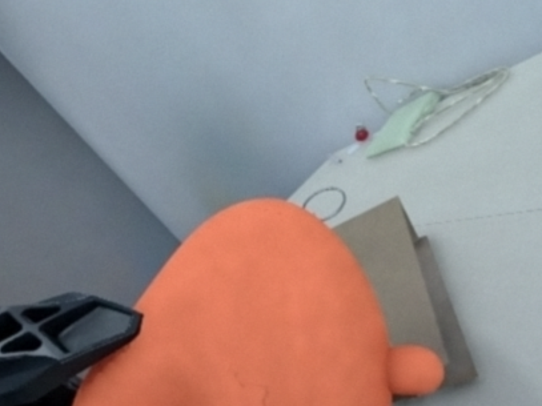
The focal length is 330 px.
Who is nearer to the camera, the light green bag at (413, 116) or the orange plush toy at (286, 342)?
1) the orange plush toy 2) the light green bag
1) the orange plush toy
Can you measure the orange plush toy at (286, 342) to the spot at pixel (53, 330)?
1) 10.1 centimeters 2) 14.6 centimeters 3) 4.8 centimeters 4) 7.0 centimeters
4) 7.0 centimeters
Could you check if the spot at pixel (237, 242) is closer to the camera than 6 centimeters?
1) Yes 2) No
2) No
Which of the spot at pixel (100, 365) and the spot at pixel (468, 361) is at the front, depth-wise?
1) the spot at pixel (100, 365) 2) the spot at pixel (468, 361)
1) the spot at pixel (100, 365)
